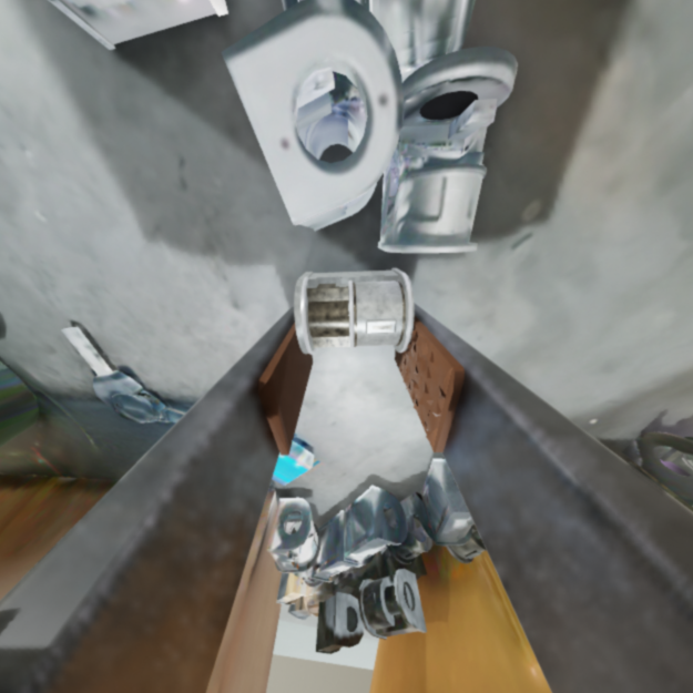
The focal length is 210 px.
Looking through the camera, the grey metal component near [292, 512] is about 6.3 inches away.
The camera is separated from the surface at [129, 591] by 0.7 inches.
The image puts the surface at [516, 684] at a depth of 4.6 inches.
